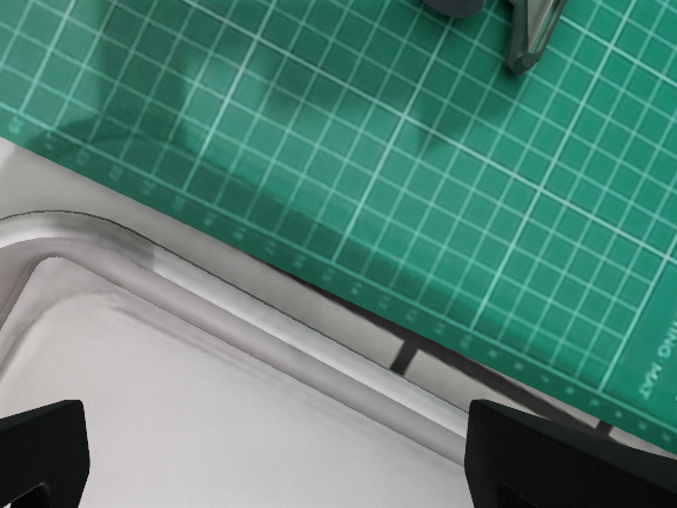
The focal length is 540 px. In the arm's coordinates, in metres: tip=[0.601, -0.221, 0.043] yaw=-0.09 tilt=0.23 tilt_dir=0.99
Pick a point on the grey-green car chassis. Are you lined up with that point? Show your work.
Grey-green car chassis: at (533, 24)
Spot straight below the gripper: (261, 348)
Error right in the image ≈ 0.082 m
Error up in the image ≈ 0.094 m
Image right, in the arm's axes = (cos(yaw), sin(yaw)) = (cos(-0.09), sin(-0.09)) = (0.996, -0.090)
Image up, in the arm's axes = (-sin(yaw), cos(yaw)) = (0.090, 0.996)
Move = error right × image right + error up × image up = 0.082 × (0.996, -0.090) + 0.094 × (0.090, 0.996) = (0.090, 0.086) m
Goal = tip + move = (0.601, -0.221) + (0.090, 0.086) = (0.691, -0.135) m
Length of the move = √(0.090² + 0.086²) = 0.124 m
Lined up (within 0.02 m)? 0.124 ≥ 0.02, so no
